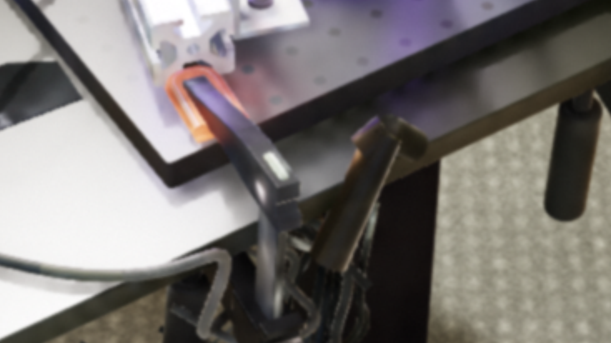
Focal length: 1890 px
1. What's the range from the camera to the point at (327,74)? Tell me briefly.
92.6 cm, roughly.
2. Let me know the depth of the point at (475,260). Tell me briefly.
I'd estimate 185.1 cm.
3. How far does the point at (335,240) lie from the point of view of this shot? Tell me briefly.
Around 90.3 cm.
4. Between the point at (70,44) and the point at (10,142), what's the distance? Tell me briefly.
Roughly 6.0 cm in a straight line.
5. Please determine whether the point at (94,325) is closer to the camera than the point at (10,142).
No.
6. Looking at this photo, what's the depth of the point at (70,44)? Tell me briefly.
94.0 cm or so.
